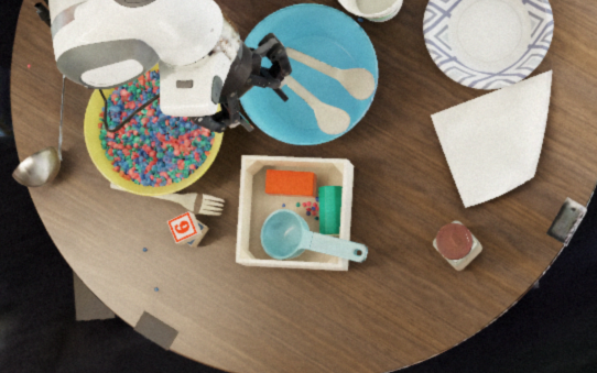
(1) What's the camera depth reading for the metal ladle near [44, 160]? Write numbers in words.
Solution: two hundred forty-nine centimetres
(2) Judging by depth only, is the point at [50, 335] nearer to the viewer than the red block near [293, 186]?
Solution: no
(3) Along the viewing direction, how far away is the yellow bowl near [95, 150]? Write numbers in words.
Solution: two hundred forty-eight centimetres
